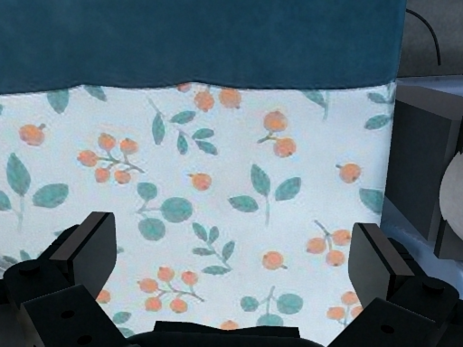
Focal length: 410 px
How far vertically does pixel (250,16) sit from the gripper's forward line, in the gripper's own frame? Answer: 95 mm up
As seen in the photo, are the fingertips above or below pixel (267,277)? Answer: above
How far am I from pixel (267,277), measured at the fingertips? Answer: approx. 352 mm
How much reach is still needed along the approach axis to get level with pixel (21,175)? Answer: approx. 291 mm
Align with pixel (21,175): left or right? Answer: left
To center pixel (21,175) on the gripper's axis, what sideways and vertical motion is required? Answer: 245 mm left, 72 mm down
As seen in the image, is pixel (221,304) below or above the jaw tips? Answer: below
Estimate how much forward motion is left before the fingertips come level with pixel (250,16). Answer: approx. 290 mm
